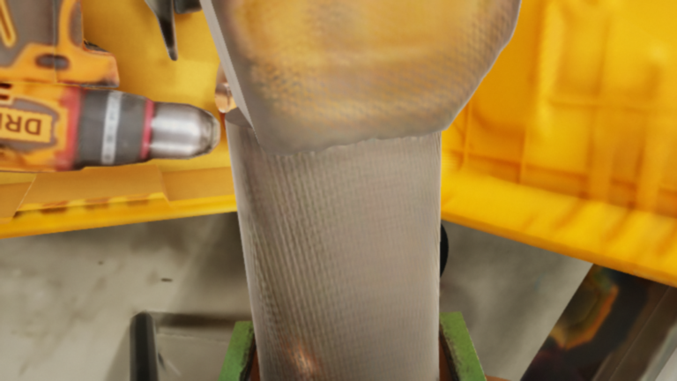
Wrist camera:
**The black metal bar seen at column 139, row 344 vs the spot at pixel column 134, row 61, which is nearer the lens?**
spot at pixel column 134, row 61

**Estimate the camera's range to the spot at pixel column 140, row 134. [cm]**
30.0

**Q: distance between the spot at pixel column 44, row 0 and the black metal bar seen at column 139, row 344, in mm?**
998

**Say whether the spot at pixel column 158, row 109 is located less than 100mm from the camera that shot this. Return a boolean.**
False

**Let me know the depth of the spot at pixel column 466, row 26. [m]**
0.082

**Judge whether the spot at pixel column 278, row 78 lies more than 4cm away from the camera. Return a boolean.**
True

